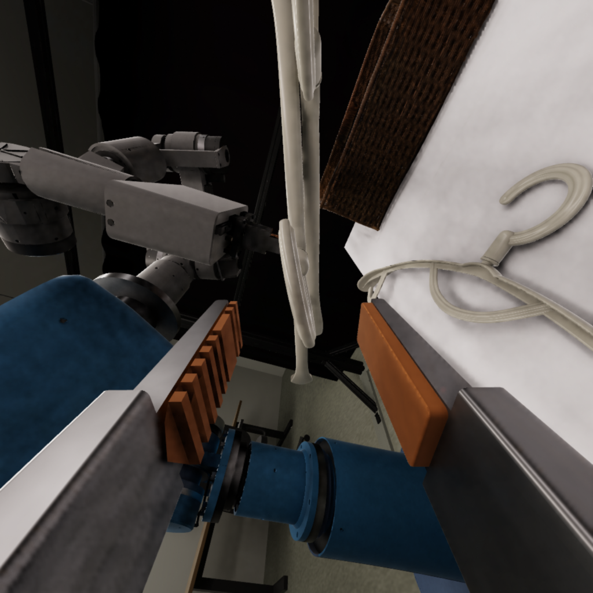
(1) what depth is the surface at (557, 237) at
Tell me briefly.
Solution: It's 6.3 inches away.
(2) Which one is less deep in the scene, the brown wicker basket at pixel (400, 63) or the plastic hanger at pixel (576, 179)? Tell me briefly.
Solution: The nearer one is the plastic hanger.
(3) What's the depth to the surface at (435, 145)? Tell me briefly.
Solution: It's 13.8 inches away.
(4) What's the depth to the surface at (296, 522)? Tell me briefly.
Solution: 14.0 inches or so.
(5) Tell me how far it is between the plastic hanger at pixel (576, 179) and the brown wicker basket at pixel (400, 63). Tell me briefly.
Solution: Around 13.0 inches.
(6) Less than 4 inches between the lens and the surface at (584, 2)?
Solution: nope
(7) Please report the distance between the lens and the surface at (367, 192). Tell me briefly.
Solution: That's 16.8 inches.
